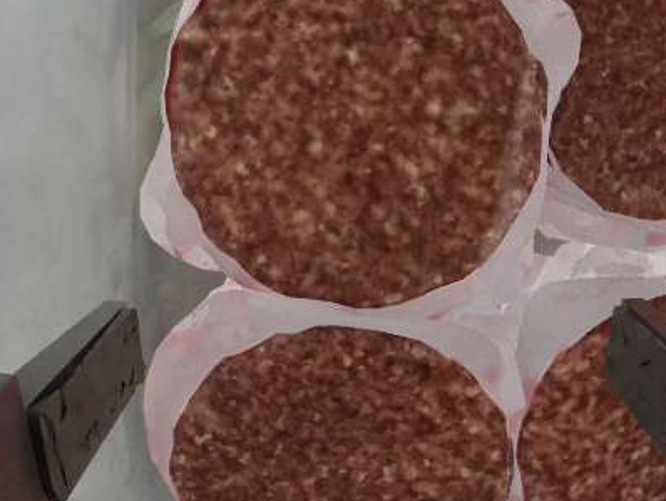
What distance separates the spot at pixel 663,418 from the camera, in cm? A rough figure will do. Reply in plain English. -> Judging by eye, the spot at pixel 663,418 is 8 cm from the camera.
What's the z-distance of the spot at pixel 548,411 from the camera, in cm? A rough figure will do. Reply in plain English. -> The spot at pixel 548,411 lies at roughly 20 cm from the camera.
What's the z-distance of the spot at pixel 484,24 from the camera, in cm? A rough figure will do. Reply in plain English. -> The distance between the lens and the spot at pixel 484,24 is 18 cm.
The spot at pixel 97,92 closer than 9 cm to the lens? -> No.
